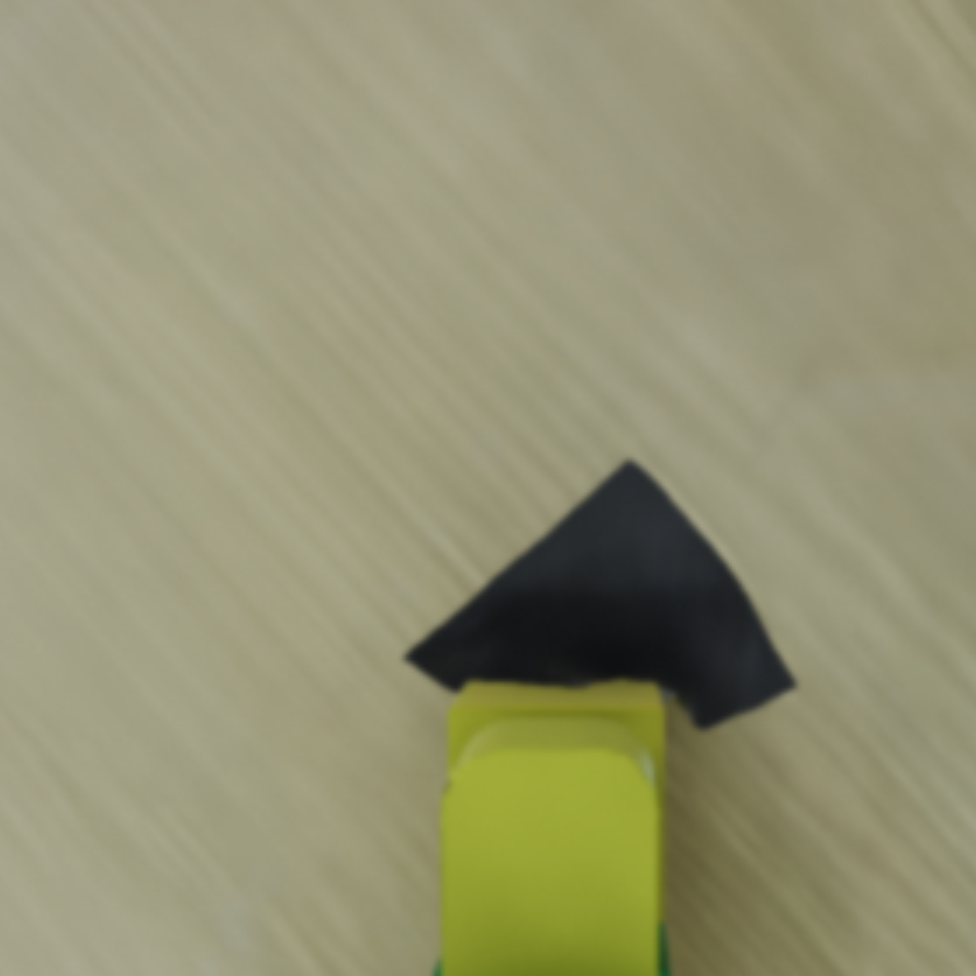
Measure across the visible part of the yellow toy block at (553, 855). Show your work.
Physical size ≈ 2.9 cm
Opposite edges: (440, 855), (663, 855)
Size in pixels = 663 − 440 = 223 px
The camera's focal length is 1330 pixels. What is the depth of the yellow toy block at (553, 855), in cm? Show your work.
Distance from the camera = focal length × physical size / size in pixels = 1330 × 2.9 / 223 = 17.3 cm
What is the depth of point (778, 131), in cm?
22.1
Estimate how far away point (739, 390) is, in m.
0.225
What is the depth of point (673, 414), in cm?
22.5
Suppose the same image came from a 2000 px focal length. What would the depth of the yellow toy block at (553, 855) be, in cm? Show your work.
Distance from the camera = focal length × physical size / size in pixels = 2000 × 2.9 / 223 = 26.0 cm
